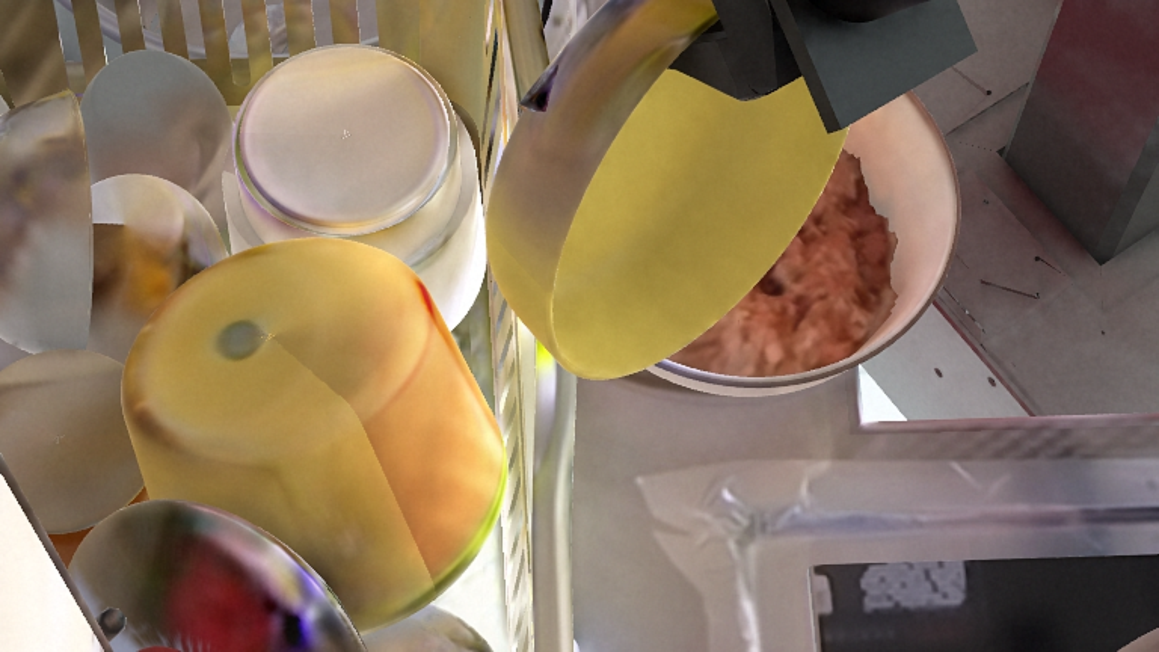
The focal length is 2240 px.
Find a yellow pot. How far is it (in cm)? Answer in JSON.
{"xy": [264, 433], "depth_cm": 84.4}
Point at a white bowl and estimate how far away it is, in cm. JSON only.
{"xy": [924, 209], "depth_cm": 106.1}
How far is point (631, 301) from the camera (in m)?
0.788
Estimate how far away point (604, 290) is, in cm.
78.7
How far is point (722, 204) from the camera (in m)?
0.801
